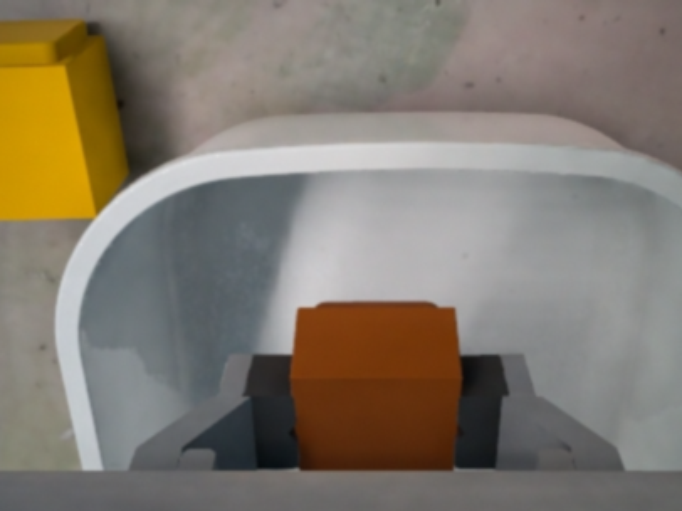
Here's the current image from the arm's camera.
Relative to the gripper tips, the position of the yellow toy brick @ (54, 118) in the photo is higher.
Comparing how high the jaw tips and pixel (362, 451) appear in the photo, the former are higher.
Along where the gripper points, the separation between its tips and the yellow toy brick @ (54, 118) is 5 cm.
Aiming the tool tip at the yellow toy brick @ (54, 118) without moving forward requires 8 cm left and 4 cm up.
